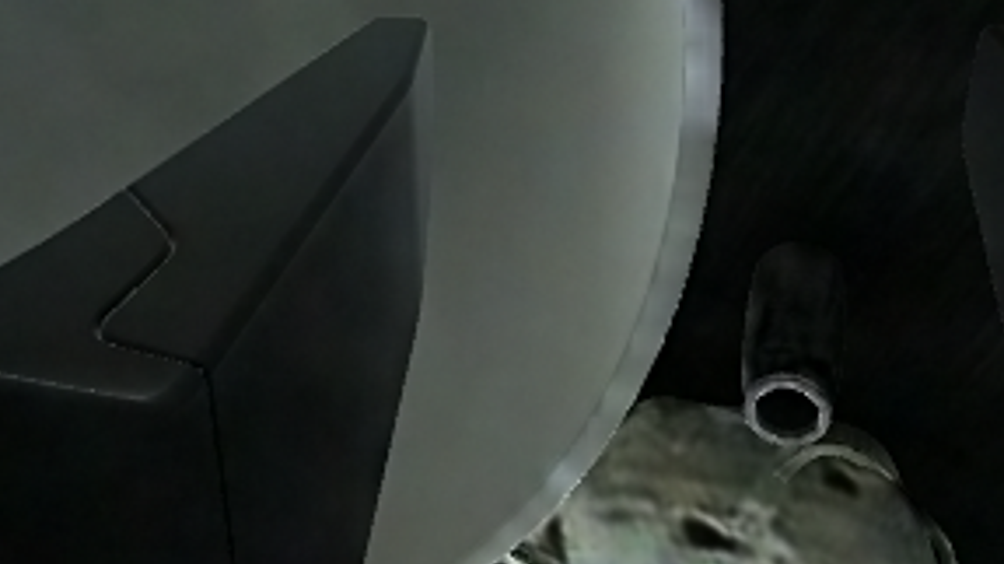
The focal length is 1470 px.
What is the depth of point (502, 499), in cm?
13.3
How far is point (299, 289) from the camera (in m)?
0.070
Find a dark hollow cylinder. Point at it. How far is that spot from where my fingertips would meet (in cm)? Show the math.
Where the fingertips would meet: pixel (699, 89), depth ≈ 10.9 cm
Dark hollow cylinder: pixel (802, 373), depth ≈ 104.1 cm
Forward = object depth - fingertip depth = 104.1 - 10.9 = 93.2 cm
Right of the fingertips ≈ 17.9 cm
Down from the fingertips ≈ 20.6 cm
Straight-line distance = √(forward² + right² + down²) = √(93.2² + 17.9² + 20.6²) = 97.1 cm
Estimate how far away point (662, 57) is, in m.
0.124
